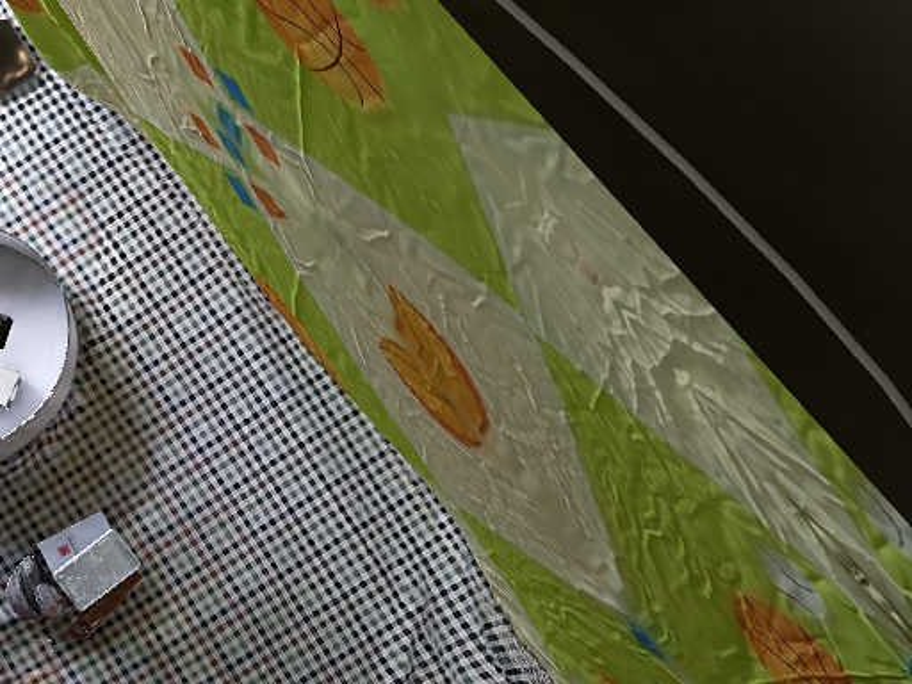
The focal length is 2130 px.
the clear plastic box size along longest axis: 0.09 m
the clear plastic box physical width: 0.05 m
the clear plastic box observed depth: 2.36 m
